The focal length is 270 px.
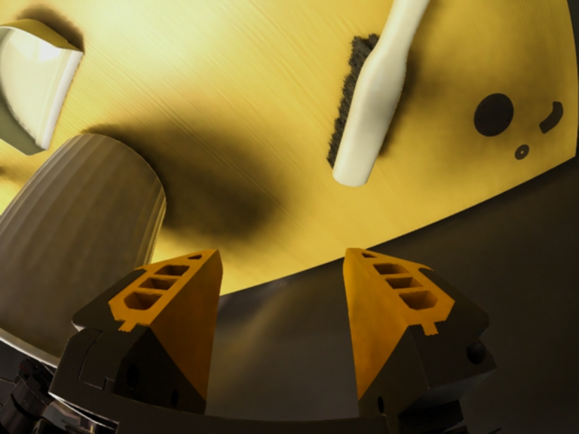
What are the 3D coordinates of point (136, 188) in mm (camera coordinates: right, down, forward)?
(-177, -33, 273)

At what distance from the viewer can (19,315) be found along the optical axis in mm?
117

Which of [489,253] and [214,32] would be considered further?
[489,253]

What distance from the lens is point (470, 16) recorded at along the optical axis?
0.155 m

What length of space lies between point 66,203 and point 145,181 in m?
0.109

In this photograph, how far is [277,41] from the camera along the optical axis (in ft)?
0.668

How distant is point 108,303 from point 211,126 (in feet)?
0.829

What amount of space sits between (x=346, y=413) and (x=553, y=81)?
432 mm

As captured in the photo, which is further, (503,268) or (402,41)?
(503,268)

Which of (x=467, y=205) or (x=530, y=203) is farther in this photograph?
(x=467, y=205)

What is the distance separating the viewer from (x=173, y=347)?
0.066 m

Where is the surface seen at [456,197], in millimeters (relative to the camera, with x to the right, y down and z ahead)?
(241, -28, 332)

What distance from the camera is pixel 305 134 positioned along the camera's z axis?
281mm

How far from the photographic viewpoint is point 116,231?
229 mm

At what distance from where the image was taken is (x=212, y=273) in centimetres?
10.5

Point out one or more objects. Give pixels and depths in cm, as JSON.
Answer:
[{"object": "small white broom", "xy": [365, 86], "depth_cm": 17.9}]

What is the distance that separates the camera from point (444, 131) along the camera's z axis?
0.257 metres

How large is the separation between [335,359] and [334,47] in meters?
0.324
